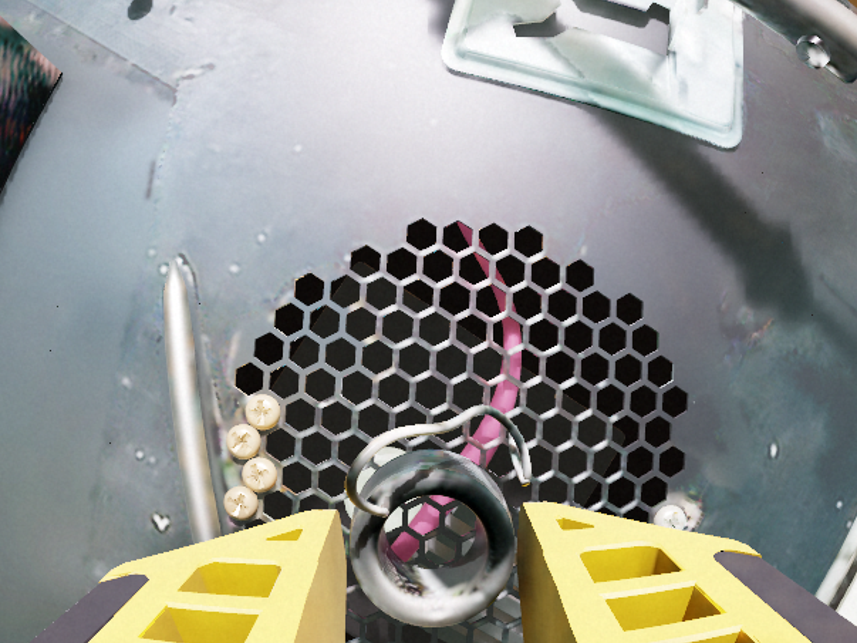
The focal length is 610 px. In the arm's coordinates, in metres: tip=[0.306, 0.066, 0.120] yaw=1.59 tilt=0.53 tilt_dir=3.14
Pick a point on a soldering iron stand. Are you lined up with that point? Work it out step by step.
Soldering iron stand: pixel (674, 93)
Going straight down, the gripper lands at: (424, 470)
Gap right in the image ~ 0.048 m
Gap up in the image ~ 0.075 m
Image right, in the arm's axes = (cos(yaw), sin(yaw)) = (cos(1.59), sin(1.59)) = (-0.019, 1.000)
Image up, in the arm's axes = (-sin(yaw), cos(yaw)) = (-1.000, -0.019)
Move = gap right * image right + gap up * image up = 0.048 * (-0.019, 1.000) + 0.075 * (-1.000, -0.019) = (-0.076, 0.047) m
New position = tip + move = (0.306, 0.066) + (-0.076, 0.047) = (0.230, 0.113) m
Distance to move = sqrt((-0.076)**2 + 0.047**2) = 0.089 m
Lined up (within 0.02 m)? 0.089 >= 0.02, so no
